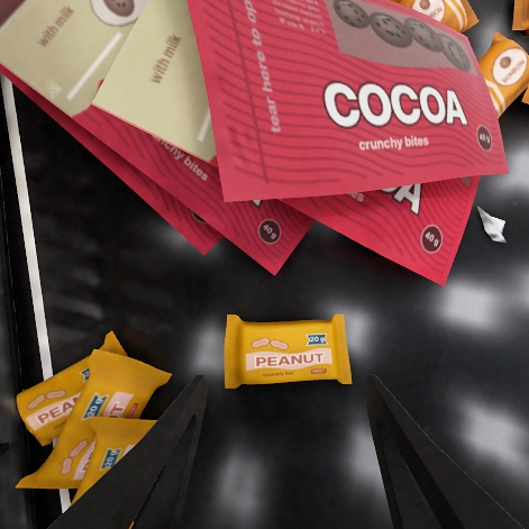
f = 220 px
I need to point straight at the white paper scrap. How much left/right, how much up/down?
Go 13.2 cm right and 5.0 cm up.
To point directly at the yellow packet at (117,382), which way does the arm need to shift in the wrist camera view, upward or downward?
Down, in the camera frame.
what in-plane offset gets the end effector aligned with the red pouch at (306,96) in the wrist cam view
Correction is 0.8 cm right and 11.7 cm up.
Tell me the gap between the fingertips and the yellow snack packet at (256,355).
Around 2.6 cm to the yellow snack packet at (256,355).
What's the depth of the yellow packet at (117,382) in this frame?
Roughly 12.6 cm.
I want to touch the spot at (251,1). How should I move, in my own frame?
That's 1.2 cm left, 14.6 cm up and 5.1 cm forward.
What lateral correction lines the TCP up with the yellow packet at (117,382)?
Probably 9.5 cm left.
